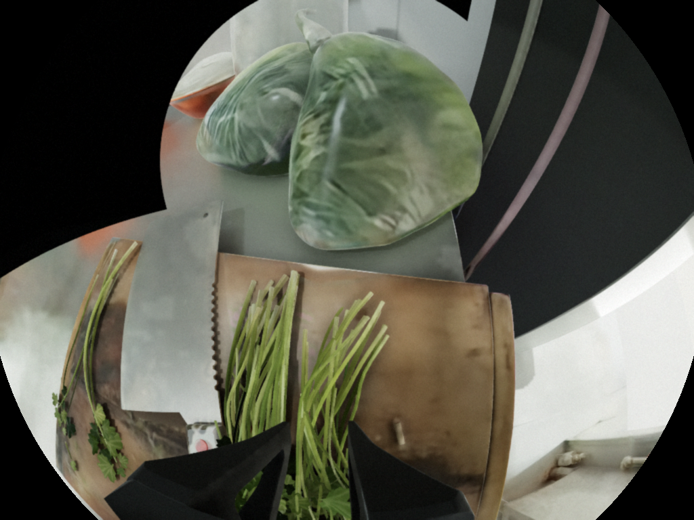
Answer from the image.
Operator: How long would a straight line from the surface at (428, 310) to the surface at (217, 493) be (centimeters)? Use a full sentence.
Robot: In the real scene, the surface at (428, 310) and the surface at (217, 493) are separated by 15.9 cm, point to point.
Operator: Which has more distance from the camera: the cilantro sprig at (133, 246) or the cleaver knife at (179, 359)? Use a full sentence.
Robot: Comparing the cleaver knife at (179, 359) with the cilantro sprig at (133, 246), the object at greater depth is the cilantro sprig.
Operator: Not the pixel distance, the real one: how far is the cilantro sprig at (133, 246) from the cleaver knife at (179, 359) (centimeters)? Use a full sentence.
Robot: As the crow flies, the cilantro sprig at (133, 246) to the cleaver knife at (179, 359) is 13.6 cm.
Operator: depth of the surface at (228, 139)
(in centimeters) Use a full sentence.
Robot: In camera coordinates, the surface at (228, 139) has a depth of 21.1 cm.
